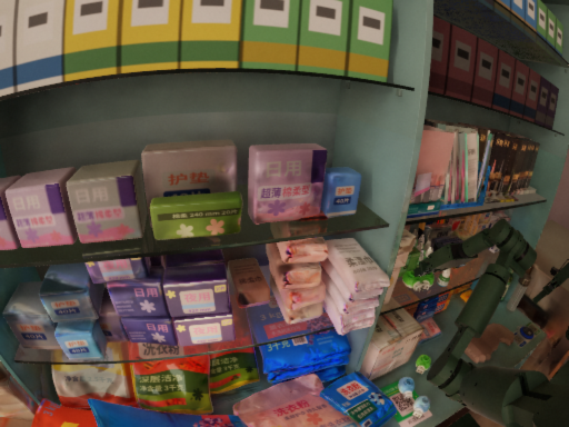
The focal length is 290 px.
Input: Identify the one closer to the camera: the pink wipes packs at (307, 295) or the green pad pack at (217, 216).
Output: The green pad pack
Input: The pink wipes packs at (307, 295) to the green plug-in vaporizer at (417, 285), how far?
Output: 399 millimeters
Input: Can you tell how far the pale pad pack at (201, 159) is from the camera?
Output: 517 millimeters
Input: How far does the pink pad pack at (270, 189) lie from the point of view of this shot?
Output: 560 millimeters
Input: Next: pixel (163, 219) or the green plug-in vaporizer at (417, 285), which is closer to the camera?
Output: Pixel (163, 219)
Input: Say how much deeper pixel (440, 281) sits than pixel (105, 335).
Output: 297 millimeters
